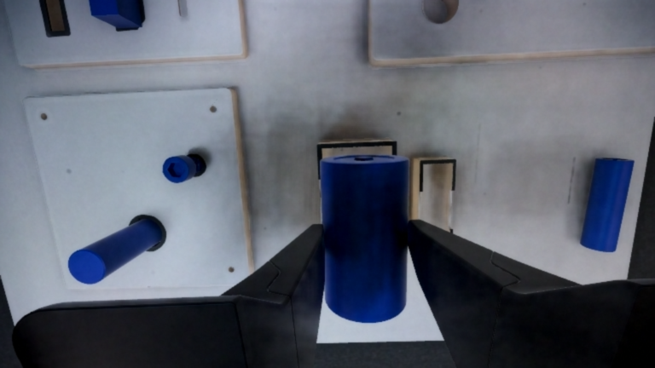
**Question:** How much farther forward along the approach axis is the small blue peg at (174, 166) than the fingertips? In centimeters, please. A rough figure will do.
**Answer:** 4 cm

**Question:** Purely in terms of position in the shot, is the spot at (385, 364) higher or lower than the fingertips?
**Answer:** Lower

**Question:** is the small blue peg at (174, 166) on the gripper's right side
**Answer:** No

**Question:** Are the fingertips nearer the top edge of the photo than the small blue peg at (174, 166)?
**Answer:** No

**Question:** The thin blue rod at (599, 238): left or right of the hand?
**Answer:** Right

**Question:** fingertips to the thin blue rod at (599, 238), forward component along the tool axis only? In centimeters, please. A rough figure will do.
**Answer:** 4 cm

